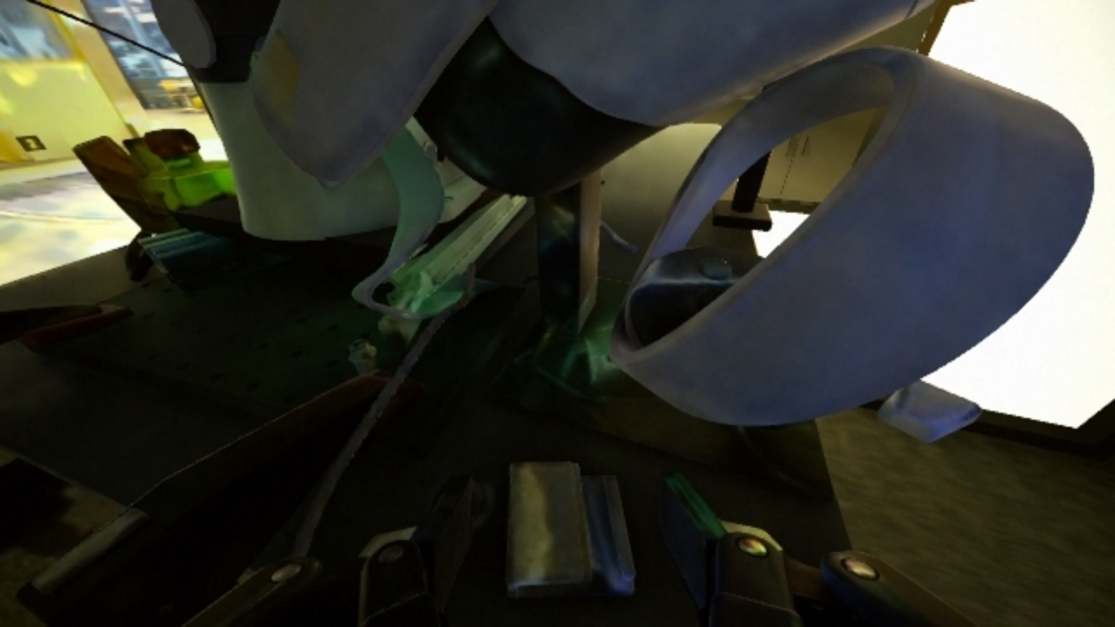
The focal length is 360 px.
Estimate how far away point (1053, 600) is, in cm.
75.7
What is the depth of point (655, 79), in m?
0.075
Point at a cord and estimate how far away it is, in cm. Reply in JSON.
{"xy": [304, 547], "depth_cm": 11.5}
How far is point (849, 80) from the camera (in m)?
0.078
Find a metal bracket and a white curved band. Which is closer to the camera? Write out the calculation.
Metal bracket: at (554, 525), depth ≈ 12.3 cm
White curved band: at (697, 326), depth ≈ 6.0 cm
Comparison: 6.0 < 12.3
Answer: white curved band
